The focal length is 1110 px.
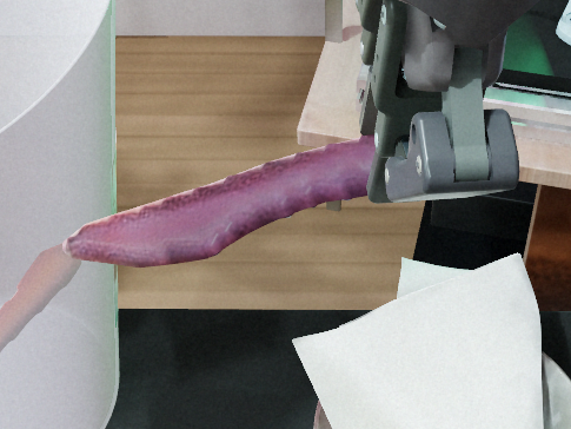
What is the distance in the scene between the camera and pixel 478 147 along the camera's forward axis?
301mm

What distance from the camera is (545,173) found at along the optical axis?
91.4 centimetres

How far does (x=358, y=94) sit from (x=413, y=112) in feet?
2.006

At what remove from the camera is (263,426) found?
75.1 centimetres

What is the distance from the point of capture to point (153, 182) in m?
1.926

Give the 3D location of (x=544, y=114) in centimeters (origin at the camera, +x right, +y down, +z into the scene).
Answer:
(21.4, -8.2, 90.7)

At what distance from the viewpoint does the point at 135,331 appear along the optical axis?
31.66 inches

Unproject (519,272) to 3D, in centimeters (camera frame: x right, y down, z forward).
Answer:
(15.5, 3.8, 73.0)

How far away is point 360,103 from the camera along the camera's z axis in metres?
0.954

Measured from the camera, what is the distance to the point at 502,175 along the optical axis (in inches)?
11.84

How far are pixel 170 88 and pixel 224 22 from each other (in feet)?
0.574

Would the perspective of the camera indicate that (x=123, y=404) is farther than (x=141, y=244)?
Yes

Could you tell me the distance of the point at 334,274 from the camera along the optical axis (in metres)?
1.784

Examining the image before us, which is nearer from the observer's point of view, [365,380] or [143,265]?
[143,265]

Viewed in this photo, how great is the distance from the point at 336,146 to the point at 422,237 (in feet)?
4.237

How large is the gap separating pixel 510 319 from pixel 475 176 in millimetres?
436

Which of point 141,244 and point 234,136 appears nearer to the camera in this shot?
point 141,244
